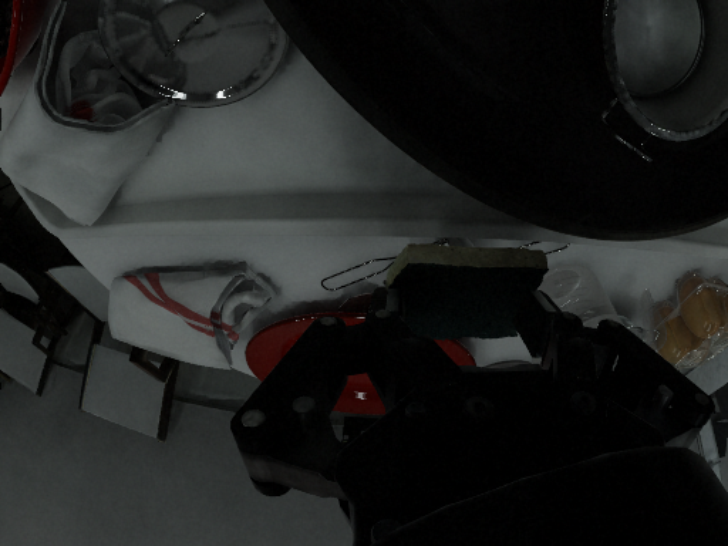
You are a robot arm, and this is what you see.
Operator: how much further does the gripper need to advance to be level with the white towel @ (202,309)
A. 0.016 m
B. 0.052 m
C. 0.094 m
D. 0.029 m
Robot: B
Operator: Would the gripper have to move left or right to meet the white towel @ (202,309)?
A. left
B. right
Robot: A
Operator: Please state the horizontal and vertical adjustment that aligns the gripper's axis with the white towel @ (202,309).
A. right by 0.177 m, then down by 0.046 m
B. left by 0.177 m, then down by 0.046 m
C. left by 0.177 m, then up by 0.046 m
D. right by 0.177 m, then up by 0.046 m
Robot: B
